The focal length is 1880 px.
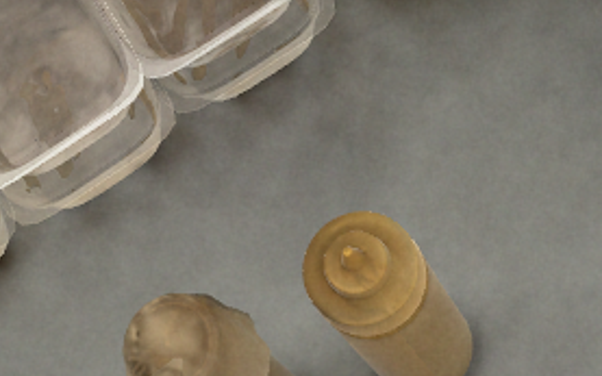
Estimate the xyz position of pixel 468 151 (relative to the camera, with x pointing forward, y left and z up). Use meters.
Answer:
(1.103, -0.097, 0.022)

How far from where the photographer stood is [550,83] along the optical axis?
43.43 inches

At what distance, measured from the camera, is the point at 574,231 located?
107.4cm

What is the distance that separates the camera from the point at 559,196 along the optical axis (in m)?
1.08

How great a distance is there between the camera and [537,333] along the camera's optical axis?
1062 millimetres

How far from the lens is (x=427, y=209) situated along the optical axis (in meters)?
1.10

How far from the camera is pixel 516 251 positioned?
107.8 centimetres

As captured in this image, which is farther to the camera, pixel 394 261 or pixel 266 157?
pixel 266 157

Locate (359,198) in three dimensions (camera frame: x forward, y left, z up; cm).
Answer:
(111.0, -3.4, -0.6)

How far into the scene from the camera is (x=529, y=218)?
1.08m

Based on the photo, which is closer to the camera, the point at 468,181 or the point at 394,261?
the point at 394,261

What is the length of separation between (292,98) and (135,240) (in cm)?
12.7

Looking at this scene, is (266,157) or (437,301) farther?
(266,157)

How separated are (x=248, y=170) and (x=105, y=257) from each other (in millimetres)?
102

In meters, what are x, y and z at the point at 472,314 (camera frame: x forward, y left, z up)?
(1.074, -0.096, -0.071)

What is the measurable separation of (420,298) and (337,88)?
0.25m

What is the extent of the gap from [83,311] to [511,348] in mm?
257

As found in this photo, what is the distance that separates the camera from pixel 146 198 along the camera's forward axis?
114.1 cm

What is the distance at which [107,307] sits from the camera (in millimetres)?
1126

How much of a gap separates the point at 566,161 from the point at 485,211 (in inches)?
2.12

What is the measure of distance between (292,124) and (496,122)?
12.2cm
